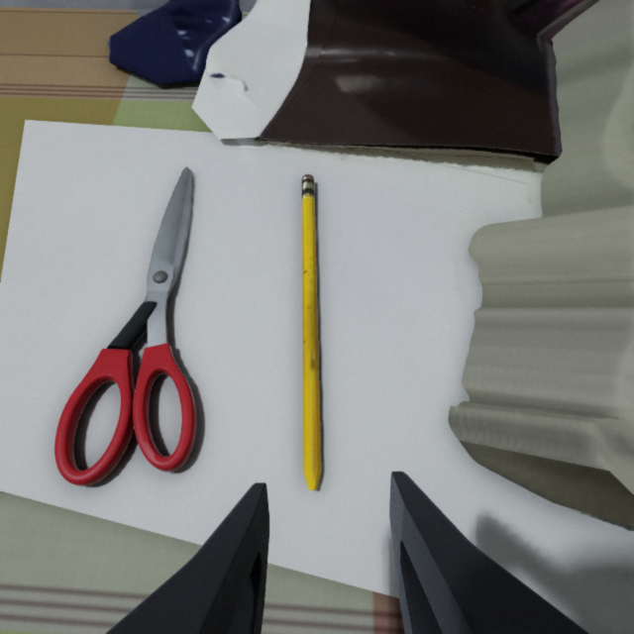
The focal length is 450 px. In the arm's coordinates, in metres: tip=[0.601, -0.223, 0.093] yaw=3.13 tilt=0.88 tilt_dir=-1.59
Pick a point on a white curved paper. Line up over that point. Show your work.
White curved paper: pixel (264, 61)
Spot straight below the gripper: (328, 521)
Gap right in the image ≈ -0.036 m
Gap up in the image ≈ 0.282 m
Image right, in the arm's axes = (cos(yaw), sin(yaw)) = (cos(3.13), sin(3.13)) = (-1.000, 0.012)
Image up, in the arm's axes = (-sin(yaw), cos(yaw)) = (-0.012, -1.000)
Move = gap right · image right + gap up · image up = -0.036 · (-1.000, 0.012) + 0.282 · (-0.012, -1.000) = (0.033, -0.282) m
New position = tip + move = (0.601, -0.223) + (0.033, -0.282) = (0.634, -0.505) m
Length of the move = √(0.033² + (-0.282)²) = 0.284 m
Already lined up (within 0.02 m)? 0.284 ≥ 0.02, so no
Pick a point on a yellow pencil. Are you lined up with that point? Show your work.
Yellow pencil: pixel (310, 400)
Spot straight below the gripper: (328, 521)
Gap right in the image ≈ -0.008 m
Gap up in the image ≈ 0.050 m
Image right, in the arm's axes = (cos(yaw), sin(yaw)) = (cos(3.13), sin(3.13)) = (-1.000, 0.012)
Image up, in the arm's axes = (-sin(yaw), cos(yaw)) = (-0.012, -1.000)
Move = gap right · image right + gap up · image up = -0.008 · (-1.000, 0.012) + 0.050 · (-0.012, -1.000) = (0.007, -0.050) m
New position = tip + move = (0.601, -0.223) + (0.007, -0.050) = (0.608, -0.273) m
Length of the move = √(0.007² + (-0.050)²) = 0.050 m
Lined up (within 0.02 m)? 0.050 ≥ 0.02, so no
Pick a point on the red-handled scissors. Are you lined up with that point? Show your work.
Red-handled scissors: pixel (163, 360)
Spot straight below the gripper: (328, 521)
Gap right in the image ≈ -0.078 m
Gap up in the image ≈ 0.071 m
Image right, in the arm's axes = (cos(yaw), sin(yaw)) = (cos(3.13), sin(3.13)) = (-1.000, 0.012)
Image up, in the arm's axes = (-sin(yaw), cos(yaw)) = (-0.012, -1.000)
Move = gap right · image right + gap up · image up = -0.078 · (-1.000, 0.012) + 0.071 · (-0.012, -1.000) = (0.077, -0.072) m
New position = tip + move = (0.601, -0.223) + (0.077, -0.072) = (0.678, -0.295) m
Length of the move = √(0.077² + (-0.072)²) = 0.105 m
Lined up (within 0.02 m)? 0.105 ≥ 0.02, so no
